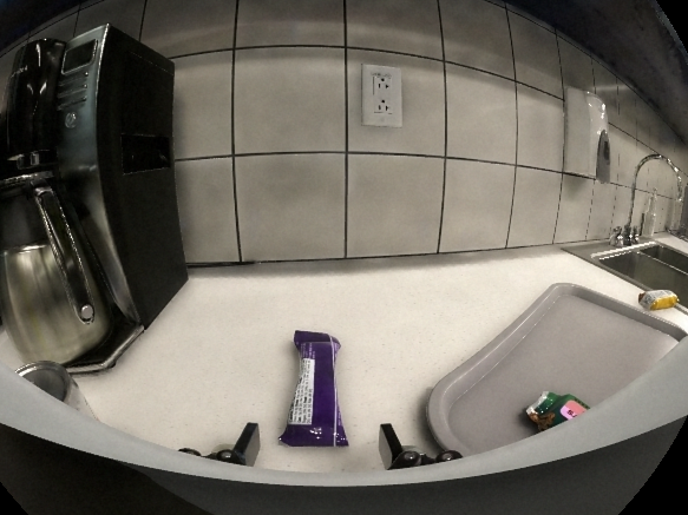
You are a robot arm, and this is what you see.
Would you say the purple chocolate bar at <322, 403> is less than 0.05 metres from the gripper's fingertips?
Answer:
yes
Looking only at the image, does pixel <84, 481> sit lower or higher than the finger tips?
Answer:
lower
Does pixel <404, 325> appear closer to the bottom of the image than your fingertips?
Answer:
no
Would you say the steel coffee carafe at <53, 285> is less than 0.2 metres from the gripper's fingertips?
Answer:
no
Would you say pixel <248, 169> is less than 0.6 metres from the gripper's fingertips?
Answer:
yes
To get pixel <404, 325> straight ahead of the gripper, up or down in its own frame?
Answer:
up
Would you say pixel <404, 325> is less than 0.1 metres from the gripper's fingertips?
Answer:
no
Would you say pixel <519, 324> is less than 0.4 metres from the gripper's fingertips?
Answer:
yes
